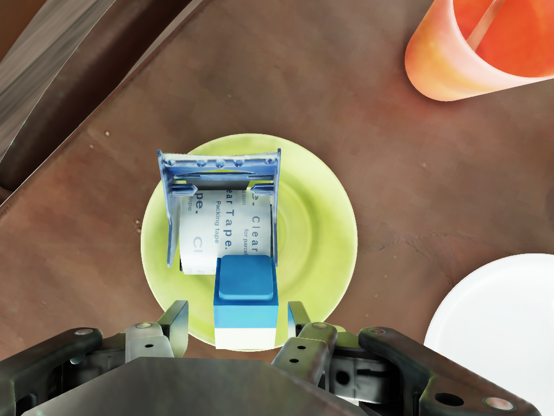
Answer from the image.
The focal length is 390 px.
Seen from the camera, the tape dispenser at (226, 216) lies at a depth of 8.3 inches.
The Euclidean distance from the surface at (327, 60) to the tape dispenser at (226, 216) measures 5.2 inches.
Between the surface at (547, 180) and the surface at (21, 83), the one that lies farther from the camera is the surface at (21, 83).
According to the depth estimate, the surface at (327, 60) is 10.4 inches from the camera.
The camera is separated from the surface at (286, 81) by 10.3 inches.
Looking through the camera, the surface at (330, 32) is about 10.4 inches away.
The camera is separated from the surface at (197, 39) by 10.1 inches.
